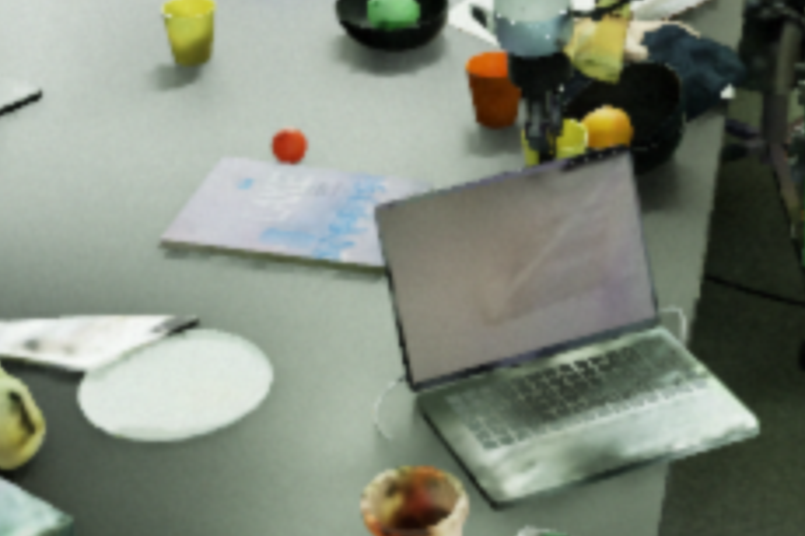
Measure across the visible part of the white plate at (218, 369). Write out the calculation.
Physical span: about 21.2 cm
Opposite edges: (94, 426), (262, 353)
Span in pixels = sqrt((262 - 94)^2 + (426 - 353)^2) = 183 px
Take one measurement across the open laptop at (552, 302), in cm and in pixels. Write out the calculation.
Physical span: about 35.7 cm
Opposite edges: (513, 171), (605, 479)
Span in pixels = sqrt((605 - 513)^2 + (479 - 171)^2) = 321 px
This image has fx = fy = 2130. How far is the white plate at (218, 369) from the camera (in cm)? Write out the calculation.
Distance from the camera = focal length * physical span / span in pixels = 2130 * 21.2 / 183 = 246.8 cm
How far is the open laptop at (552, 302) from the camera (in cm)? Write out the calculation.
Distance from the camera = focal length * physical span / span in pixels = 2130 * 35.7 / 321 = 236.9 cm
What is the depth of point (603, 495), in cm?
213.2
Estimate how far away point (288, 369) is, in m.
2.367
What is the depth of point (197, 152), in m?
2.837
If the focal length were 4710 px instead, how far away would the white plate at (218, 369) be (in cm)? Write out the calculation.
Distance from the camera = focal length * physical span / span in pixels = 4710 * 21.2 / 183 = 545.6 cm
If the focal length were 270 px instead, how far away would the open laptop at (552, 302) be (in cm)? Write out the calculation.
Distance from the camera = focal length * physical span / span in pixels = 270 * 35.7 / 321 = 30.0 cm
